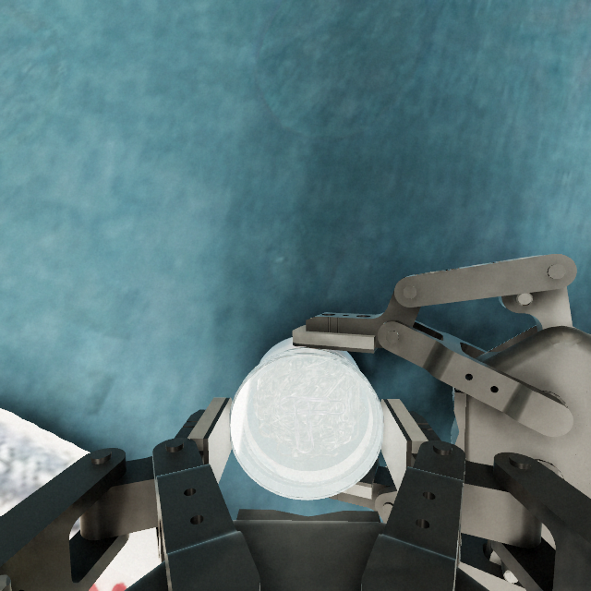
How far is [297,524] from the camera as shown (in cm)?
7.5

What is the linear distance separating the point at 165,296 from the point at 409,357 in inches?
4.86

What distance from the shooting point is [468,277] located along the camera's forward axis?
132 mm

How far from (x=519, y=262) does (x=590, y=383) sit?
0.153 feet

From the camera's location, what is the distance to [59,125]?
18.2cm

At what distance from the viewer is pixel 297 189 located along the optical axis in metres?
0.181

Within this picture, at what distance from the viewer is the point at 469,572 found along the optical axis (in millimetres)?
140

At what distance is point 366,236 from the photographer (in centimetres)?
18.2

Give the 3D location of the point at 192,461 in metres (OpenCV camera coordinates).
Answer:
(-0.028, 0.045, 0.097)

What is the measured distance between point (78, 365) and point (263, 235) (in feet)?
0.396

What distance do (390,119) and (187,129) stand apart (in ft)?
0.328

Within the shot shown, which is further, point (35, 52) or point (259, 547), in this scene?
point (35, 52)

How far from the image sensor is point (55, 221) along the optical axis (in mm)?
186

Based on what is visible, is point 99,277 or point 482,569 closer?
point 482,569

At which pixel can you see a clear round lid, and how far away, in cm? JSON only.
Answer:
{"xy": [302, 411], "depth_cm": 14.3}

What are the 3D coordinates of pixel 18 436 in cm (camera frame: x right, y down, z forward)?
(-12.5, 6.3, 16.2)

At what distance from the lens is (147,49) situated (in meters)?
0.177
